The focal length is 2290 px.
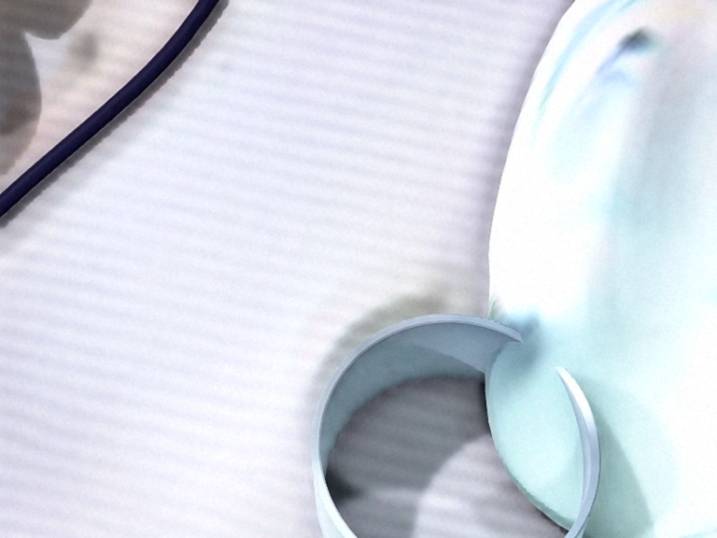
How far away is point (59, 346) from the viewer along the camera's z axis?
699mm

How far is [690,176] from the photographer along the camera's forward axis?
68.4 centimetres

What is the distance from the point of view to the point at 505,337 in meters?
0.646

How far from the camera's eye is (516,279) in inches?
25.56

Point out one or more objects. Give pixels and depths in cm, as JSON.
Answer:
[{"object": "dark navy power cord", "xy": [140, 84], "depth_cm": 72.2}, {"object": "tape core", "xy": [391, 358], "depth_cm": 66.4}]

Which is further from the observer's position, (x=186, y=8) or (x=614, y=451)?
(x=186, y=8)

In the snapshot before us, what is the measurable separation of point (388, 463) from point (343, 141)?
106 millimetres

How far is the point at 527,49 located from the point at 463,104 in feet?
0.092

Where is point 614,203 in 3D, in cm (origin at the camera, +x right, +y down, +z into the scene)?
(7.3, -1.9, 64.9)

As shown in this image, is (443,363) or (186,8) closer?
(443,363)

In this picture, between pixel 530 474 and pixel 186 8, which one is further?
pixel 186 8

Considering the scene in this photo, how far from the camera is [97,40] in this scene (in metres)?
0.733

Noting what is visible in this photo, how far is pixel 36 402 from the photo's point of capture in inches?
27.27

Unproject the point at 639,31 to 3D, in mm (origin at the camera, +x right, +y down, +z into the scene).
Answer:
(83, -71, 680)

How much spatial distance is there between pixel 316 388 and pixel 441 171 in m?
0.081

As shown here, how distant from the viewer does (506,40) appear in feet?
2.402

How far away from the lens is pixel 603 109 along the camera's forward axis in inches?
25.76
